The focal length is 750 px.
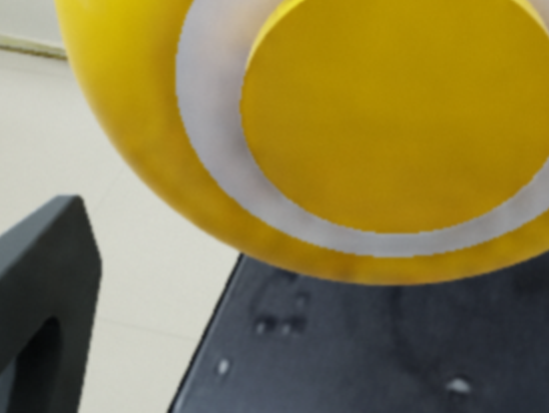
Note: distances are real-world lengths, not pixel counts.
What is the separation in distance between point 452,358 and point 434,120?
9.35 inches

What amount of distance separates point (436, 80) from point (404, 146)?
0.042 ft

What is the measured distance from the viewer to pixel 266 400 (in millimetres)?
320

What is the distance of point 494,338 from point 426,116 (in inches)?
9.69

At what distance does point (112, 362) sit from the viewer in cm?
125.2

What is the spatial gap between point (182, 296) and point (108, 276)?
0.472 ft

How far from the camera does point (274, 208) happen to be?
0.130 metres

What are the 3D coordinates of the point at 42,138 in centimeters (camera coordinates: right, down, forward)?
(-49.0, -14.7, 164.2)

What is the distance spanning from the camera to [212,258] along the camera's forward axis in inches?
54.45

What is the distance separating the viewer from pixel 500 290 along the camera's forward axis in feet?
1.143

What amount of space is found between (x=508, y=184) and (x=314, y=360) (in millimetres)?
227

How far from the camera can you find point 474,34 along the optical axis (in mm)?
98

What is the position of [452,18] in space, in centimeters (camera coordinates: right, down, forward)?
(2.4, -2.5, 9.7)

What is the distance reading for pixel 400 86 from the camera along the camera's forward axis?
0.345 ft

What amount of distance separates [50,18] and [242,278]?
1619 mm

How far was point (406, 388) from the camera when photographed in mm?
319

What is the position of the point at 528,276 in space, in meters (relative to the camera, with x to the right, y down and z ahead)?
(0.121, 0.034, 0.352)

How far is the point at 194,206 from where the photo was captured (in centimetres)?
13.4
